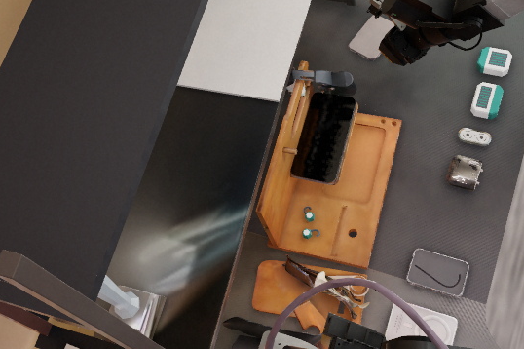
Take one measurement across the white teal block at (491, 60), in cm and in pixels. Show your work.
Real size ≈ 5.4 cm
Edge pixels: (478, 58), (510, 64)
Size in the image = √((510 − 478)² + (64 − 58)²) = 33 px
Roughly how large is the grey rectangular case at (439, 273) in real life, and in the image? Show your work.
Real size ≈ 8.9 cm
Edge pixels: (410, 265), (466, 281)
Size in the image = √((466 − 410)² + (281 − 265)²) = 58 px
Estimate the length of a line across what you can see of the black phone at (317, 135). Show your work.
Real size ≈ 8.0 cm
Edge pixels: (300, 131), (346, 143)
Size in the image = √((346 − 300)² + (143 − 131)²) = 48 px
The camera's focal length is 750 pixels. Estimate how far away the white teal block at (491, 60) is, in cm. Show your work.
Distance from the camera = focal length × real size ÷ size in the image = 750 × 5.4 ÷ 33 = 122.7 cm
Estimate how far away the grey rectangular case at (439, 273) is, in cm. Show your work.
Distance from the camera = focal length × real size ÷ size in the image = 750 × 8.9 ÷ 58 = 115.1 cm
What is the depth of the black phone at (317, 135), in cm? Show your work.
Distance from the camera = focal length × real size ÷ size in the image = 750 × 8.0 ÷ 48 = 125.0 cm
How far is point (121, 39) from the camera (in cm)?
83.3
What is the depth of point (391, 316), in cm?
117.3
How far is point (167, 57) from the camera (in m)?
0.81
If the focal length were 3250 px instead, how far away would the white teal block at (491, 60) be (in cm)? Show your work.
Distance from the camera = focal length × real size ÷ size in the image = 3250 × 5.4 ÷ 33 = 531.8 cm
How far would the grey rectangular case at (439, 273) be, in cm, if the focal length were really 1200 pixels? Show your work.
Distance from the camera = focal length × real size ÷ size in the image = 1200 × 8.9 ÷ 58 = 184.1 cm
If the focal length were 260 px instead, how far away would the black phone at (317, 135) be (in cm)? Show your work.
Distance from the camera = focal length × real size ÷ size in the image = 260 × 8.0 ÷ 48 = 43.3 cm
